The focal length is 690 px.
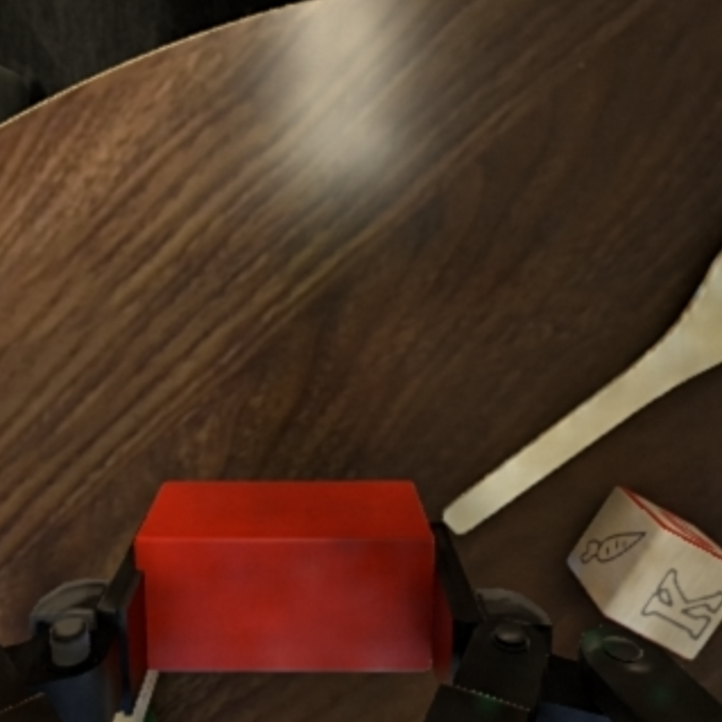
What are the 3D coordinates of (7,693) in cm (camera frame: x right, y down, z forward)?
(-5.2, 4.9, 10.1)

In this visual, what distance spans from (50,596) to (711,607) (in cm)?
17.2

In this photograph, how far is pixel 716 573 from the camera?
20.1 centimetres

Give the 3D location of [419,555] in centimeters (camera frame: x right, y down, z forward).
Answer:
(1.1, 3.8, 14.0)

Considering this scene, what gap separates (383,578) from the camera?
14.1 cm

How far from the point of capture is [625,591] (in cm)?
20.0

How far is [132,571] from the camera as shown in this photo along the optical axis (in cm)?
13.6

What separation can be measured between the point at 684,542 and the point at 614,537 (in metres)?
0.020

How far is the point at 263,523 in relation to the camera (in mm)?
143

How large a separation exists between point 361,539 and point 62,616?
57 millimetres

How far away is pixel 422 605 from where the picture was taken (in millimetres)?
143

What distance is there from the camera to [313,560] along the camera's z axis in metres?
0.139

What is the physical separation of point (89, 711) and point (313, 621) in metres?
0.045

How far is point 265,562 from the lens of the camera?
13.8cm
